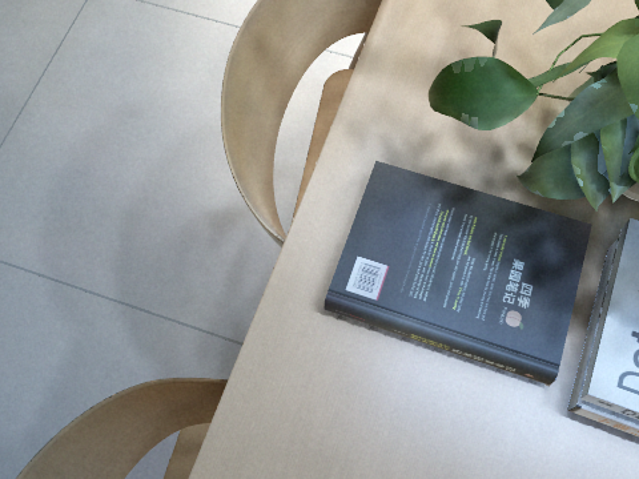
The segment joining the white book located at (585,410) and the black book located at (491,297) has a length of 0.14 m.
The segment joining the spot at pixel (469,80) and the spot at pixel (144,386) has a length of 0.46 m.
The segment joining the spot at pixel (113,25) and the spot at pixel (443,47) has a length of 1.26 m.
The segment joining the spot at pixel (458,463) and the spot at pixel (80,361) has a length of 1.06 m.
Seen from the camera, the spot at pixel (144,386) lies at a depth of 0.71 m.
